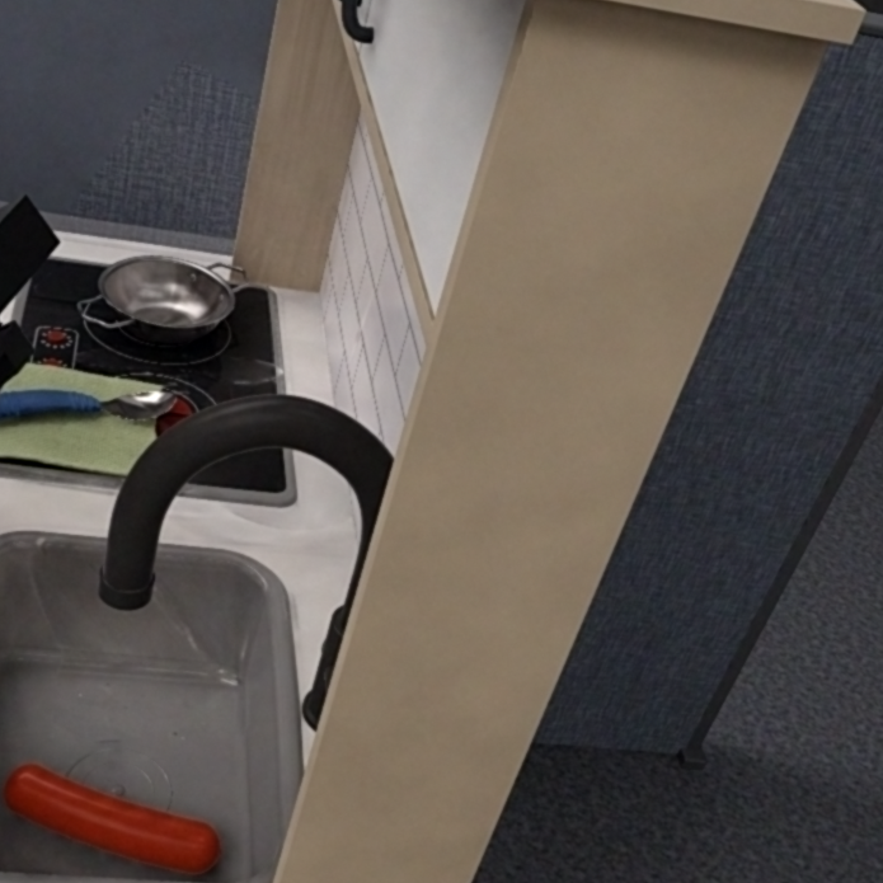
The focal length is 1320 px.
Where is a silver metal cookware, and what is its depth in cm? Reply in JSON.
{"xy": [151, 310], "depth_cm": 98.3}
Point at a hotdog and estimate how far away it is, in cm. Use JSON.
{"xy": [134, 837], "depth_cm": 66.0}
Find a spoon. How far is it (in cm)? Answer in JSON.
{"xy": [142, 409], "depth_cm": 87.3}
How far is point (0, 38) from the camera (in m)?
1.051
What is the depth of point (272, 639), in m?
0.729
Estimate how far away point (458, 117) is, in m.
0.445
